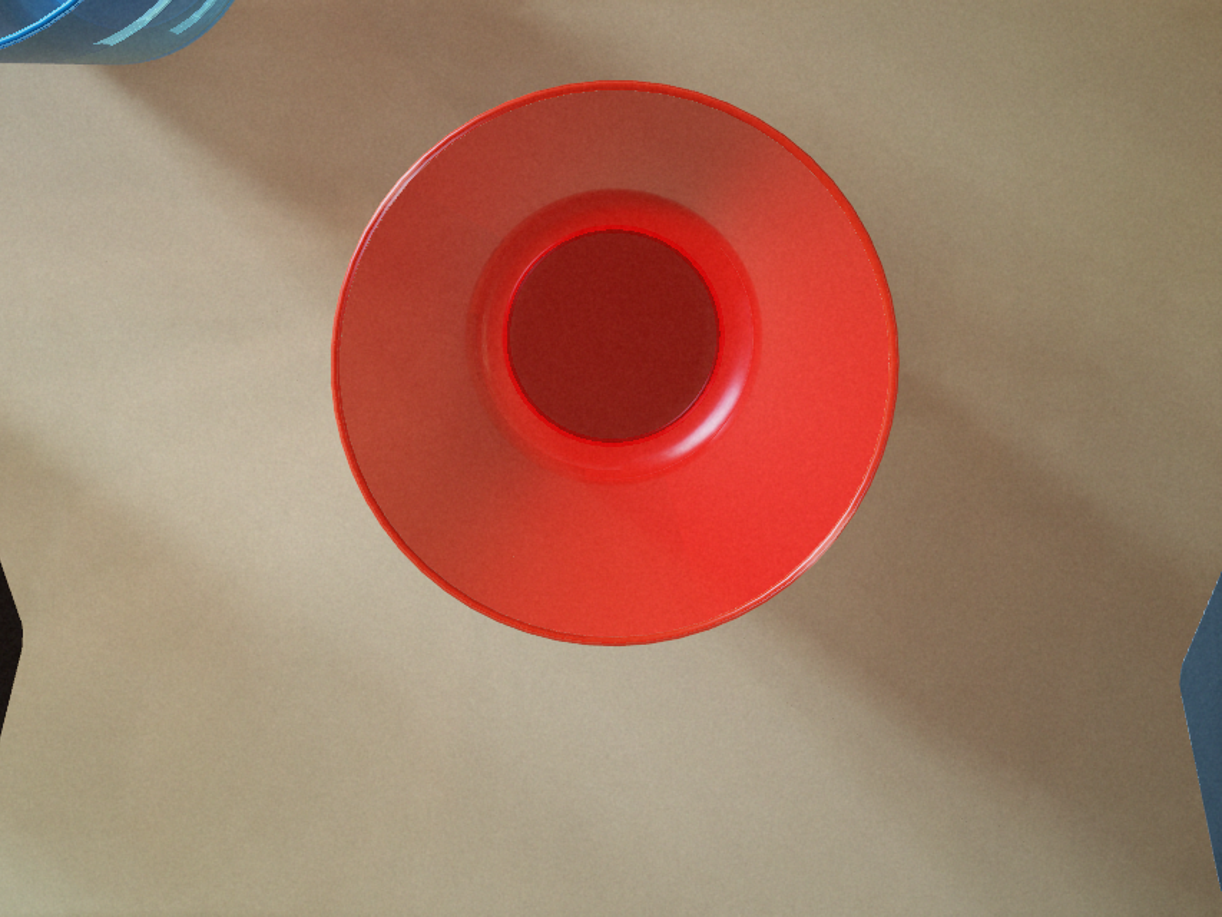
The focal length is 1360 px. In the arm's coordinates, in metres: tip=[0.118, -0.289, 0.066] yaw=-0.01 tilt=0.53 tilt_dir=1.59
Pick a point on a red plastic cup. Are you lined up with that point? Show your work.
Red plastic cup: at (672, 431)
Where the gripper would land: (605, 400)
Error right in the image ≈ 0.013 m
Error up in the image ≈ -0.006 m
Image right, in the arm's axes = (cos(yaw), sin(yaw)) = (cos(-0.01), sin(-0.01)) = (1.000, -0.010)
Image up, in the arm's axes = (-sin(yaw), cos(yaw)) = (0.010, 1.000)
Move = error right × image right + error up × image up = 0.013 × (1.000, -0.010) + (-0.006) × (0.010, 1.000) = (0.013, -0.006) m
Goal = tip + move = (0.118, -0.289) + (0.013, -0.006) = (0.131, -0.295) m
Length of the move = √(0.013² + (-0.006)²) = 0.014 m
Lined up (within 0.02 m)? 0.014 < 0.02, so yes
